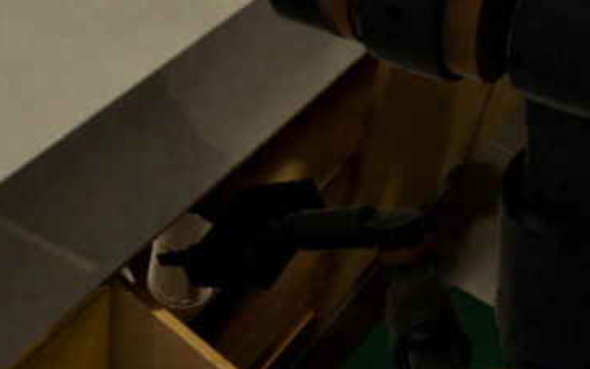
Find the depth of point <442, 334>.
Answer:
~30.5 in
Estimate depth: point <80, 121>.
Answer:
~27.3 in
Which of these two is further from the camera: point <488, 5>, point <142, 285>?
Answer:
point <142, 285>
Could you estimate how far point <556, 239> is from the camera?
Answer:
~18.9 in
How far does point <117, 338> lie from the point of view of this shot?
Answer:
~37.2 in
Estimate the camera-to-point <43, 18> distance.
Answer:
~30.3 in
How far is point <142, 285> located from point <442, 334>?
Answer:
~20.4 in
